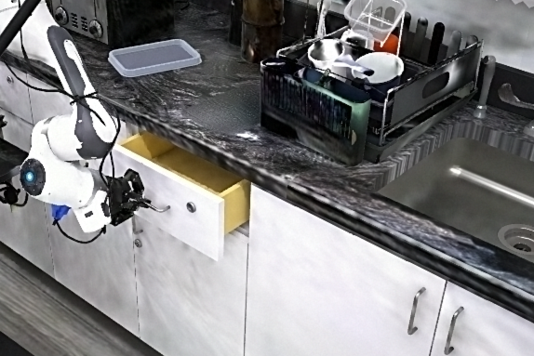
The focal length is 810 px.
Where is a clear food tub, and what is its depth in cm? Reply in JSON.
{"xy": [381, 14], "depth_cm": 173.0}
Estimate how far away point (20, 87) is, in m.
2.23
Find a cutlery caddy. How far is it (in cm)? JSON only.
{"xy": [322, 111], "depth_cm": 165.1}
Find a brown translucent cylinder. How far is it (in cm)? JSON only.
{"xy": [269, 29], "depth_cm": 204.6}
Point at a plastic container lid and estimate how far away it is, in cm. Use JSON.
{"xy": [180, 49], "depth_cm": 217.5}
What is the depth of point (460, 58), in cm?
178.1
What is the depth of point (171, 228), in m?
1.84
